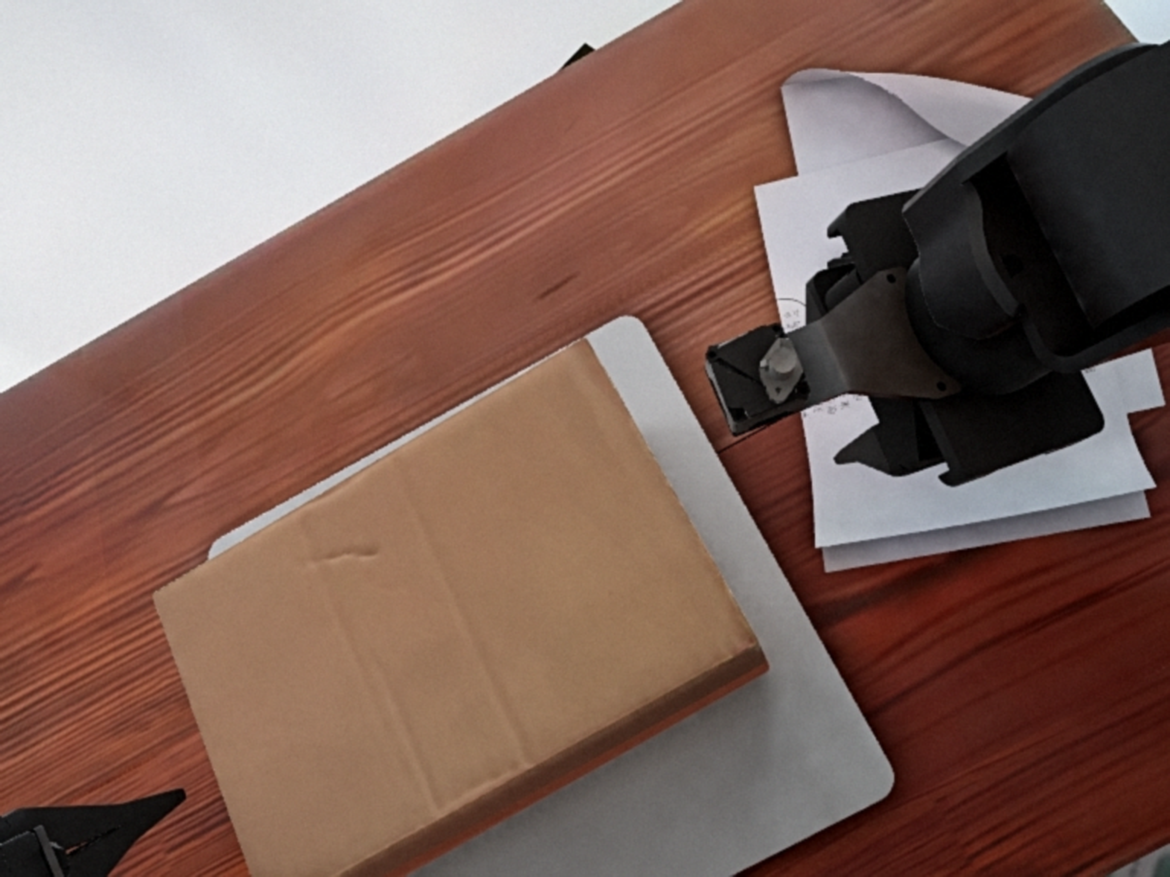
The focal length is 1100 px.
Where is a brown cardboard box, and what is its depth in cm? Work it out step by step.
Position in the image: (540, 492)
Opposite edges: (210, 761), (677, 498)
Span in the image = √((677 - 210)² + (761 - 498)²) = 536 px
Real span ≈ 21.0 cm
Distance from the camera = focal length × real span / span in the image = 1100 × 21.0 / 536 = 43.1 cm
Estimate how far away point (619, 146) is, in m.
0.63
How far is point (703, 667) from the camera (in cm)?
39.8
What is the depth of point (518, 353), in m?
0.60
